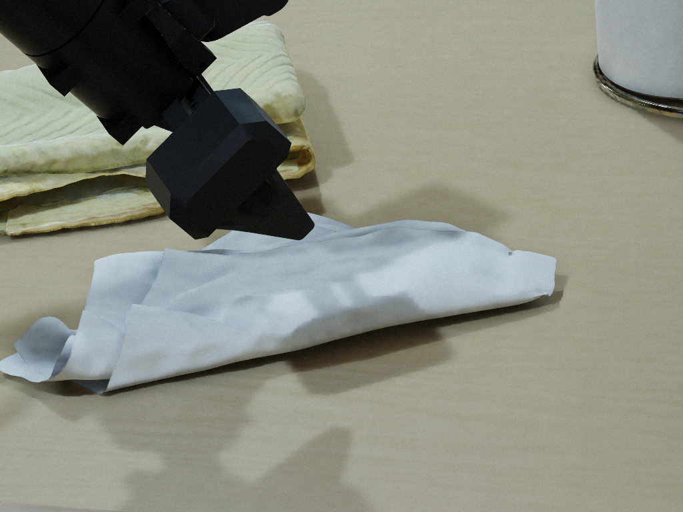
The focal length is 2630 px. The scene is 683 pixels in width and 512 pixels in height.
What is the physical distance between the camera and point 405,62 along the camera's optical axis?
64.55 inches

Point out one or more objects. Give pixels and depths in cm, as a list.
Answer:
- white towel (157, 295): 133.9 cm

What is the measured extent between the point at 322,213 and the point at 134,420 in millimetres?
236

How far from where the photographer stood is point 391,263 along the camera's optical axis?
4.404ft

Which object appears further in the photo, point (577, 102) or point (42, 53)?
point (577, 102)

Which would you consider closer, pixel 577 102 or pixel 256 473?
pixel 256 473

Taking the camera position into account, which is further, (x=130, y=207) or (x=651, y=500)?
(x=130, y=207)

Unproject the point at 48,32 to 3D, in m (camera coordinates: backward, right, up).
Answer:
(-1.172, -0.131, 0.100)

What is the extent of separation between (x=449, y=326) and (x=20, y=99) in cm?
33.3

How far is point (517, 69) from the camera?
5.308ft

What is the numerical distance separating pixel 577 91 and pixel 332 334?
347 millimetres

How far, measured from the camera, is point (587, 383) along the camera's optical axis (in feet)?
4.137

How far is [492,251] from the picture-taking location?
1.353 meters

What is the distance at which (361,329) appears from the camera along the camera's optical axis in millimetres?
1307

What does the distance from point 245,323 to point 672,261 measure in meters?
0.235

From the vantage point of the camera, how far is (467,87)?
1597mm

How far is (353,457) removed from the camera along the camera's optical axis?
47.73 inches

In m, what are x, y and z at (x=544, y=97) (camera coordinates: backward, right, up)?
(-1.577, 0.122, 0.095)
